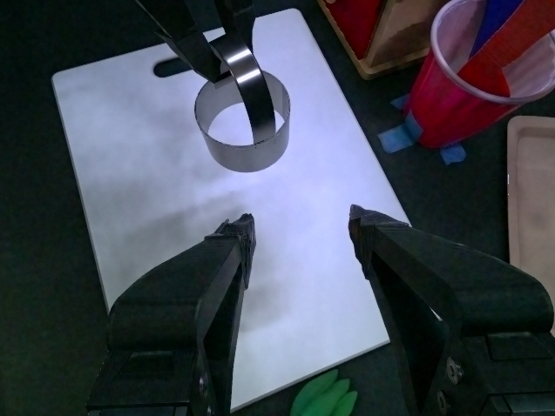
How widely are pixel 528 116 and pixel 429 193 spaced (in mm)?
134

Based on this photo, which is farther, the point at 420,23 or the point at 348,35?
the point at 348,35

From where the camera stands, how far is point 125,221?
12.85 inches

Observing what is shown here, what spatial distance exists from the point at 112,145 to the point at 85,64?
0.338ft

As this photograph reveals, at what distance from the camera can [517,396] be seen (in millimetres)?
66

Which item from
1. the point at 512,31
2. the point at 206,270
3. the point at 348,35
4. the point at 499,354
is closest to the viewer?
the point at 499,354

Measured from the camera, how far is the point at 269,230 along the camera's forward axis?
0.33m

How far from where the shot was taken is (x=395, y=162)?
14.12 inches

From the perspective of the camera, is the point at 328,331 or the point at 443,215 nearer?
the point at 328,331

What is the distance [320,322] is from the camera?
30.4 cm

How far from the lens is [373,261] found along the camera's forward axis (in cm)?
13.0

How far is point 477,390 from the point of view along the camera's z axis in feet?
0.23

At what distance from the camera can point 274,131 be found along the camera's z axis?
0.20m

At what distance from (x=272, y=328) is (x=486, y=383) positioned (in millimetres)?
247

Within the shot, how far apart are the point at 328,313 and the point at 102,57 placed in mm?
353

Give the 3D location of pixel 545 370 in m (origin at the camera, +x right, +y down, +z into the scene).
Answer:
(0.051, 0.031, 0.069)

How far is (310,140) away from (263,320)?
17.6 centimetres

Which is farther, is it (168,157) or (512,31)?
(168,157)

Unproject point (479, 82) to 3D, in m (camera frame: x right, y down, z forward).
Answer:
(0.149, -0.093, 0.265)

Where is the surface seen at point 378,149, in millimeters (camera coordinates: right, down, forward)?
(102, -59, 363)

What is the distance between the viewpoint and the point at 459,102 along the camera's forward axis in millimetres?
276

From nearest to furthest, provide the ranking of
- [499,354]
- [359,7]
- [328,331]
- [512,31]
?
[499,354]
[512,31]
[328,331]
[359,7]

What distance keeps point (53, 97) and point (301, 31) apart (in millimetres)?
271
